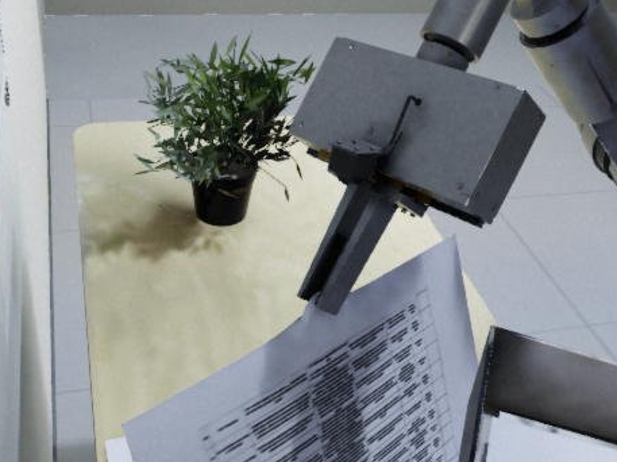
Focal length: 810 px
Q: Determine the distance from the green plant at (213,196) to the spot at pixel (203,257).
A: 3.0 inches
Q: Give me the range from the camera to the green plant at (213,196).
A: 38.8 inches
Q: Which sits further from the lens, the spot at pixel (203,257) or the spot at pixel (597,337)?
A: the spot at pixel (597,337)
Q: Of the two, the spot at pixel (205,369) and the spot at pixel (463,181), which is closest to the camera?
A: the spot at pixel (463,181)
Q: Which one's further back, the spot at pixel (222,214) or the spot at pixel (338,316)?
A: the spot at pixel (222,214)
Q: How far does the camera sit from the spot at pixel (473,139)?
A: 20.3 inches
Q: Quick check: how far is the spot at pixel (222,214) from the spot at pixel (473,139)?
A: 21.0 inches
